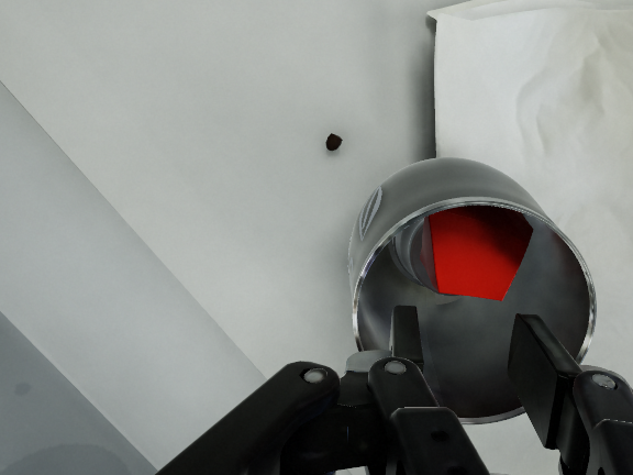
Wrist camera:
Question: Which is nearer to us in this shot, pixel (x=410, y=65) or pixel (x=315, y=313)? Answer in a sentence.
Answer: It's pixel (x=410, y=65).

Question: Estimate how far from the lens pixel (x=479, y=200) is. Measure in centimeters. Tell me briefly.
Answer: 16.0 cm or so.

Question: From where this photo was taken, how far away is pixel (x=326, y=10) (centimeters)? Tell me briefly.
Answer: Estimated at 25.8 cm.

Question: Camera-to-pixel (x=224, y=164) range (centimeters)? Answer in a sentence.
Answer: The depth is 28.4 cm.

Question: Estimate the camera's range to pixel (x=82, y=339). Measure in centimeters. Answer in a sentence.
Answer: Pixel (x=82, y=339) sits about 21.9 cm away.

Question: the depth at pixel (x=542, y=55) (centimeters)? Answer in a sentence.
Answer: It's about 24.2 cm away.

